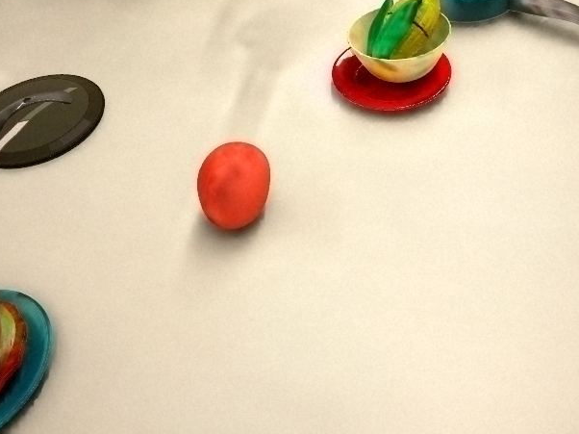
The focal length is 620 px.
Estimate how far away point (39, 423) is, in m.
0.33
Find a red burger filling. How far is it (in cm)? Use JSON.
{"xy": [13, 354], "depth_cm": 33.8}
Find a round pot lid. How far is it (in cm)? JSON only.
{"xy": [29, 123], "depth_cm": 48.7}
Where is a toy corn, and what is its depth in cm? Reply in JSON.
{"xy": [393, 21], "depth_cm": 47.2}
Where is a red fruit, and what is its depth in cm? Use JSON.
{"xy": [230, 183], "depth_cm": 37.7}
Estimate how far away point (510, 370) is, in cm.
33.2
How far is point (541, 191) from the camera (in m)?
0.42
